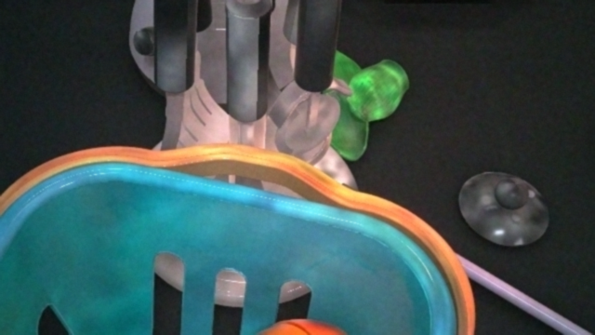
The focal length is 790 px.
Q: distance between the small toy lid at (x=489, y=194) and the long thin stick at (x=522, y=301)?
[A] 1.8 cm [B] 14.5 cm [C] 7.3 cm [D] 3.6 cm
[C]
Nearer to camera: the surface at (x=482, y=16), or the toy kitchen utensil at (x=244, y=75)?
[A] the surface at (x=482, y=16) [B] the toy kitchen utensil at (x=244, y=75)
[B]
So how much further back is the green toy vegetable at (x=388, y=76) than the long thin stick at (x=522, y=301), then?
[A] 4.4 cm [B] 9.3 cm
[B]
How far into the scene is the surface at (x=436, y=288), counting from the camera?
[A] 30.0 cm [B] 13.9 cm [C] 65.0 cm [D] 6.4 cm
[A]
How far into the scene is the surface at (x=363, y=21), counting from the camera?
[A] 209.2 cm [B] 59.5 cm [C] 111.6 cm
[B]
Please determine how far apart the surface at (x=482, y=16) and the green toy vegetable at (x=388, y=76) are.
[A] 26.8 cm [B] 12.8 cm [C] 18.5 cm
[B]
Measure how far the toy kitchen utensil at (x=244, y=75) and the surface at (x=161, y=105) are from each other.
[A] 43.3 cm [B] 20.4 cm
[B]
